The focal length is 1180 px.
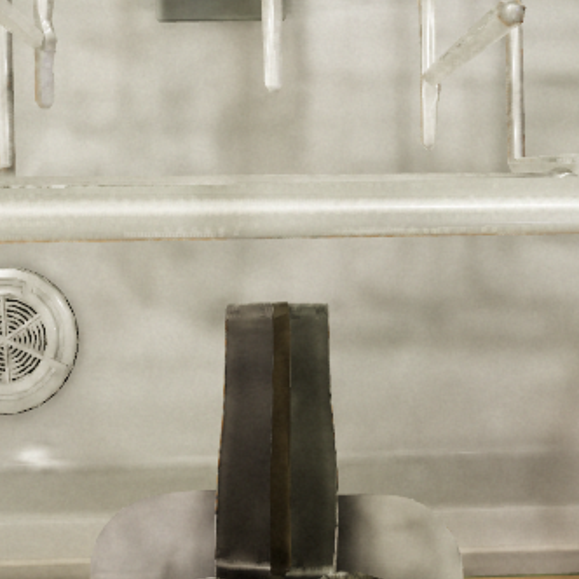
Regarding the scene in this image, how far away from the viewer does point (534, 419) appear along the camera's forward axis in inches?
25.98

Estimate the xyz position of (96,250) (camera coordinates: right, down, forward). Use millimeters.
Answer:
(-108, -22, 659)

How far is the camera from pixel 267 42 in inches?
9.37

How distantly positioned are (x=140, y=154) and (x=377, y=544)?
0.558m

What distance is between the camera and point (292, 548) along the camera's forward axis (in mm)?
111

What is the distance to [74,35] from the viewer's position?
65.5 centimetres

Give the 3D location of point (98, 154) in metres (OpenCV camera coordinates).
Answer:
(-0.107, -0.076, 0.657)

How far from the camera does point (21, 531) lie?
633 millimetres

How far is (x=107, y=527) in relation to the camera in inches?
4.62

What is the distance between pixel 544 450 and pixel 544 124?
0.595 feet

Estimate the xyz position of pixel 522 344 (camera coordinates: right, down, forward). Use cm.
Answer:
(13.0, 3.0, 65.8)

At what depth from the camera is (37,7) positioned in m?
0.245

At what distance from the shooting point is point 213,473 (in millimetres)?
658

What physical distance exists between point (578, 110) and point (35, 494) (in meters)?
0.366

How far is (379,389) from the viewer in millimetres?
660
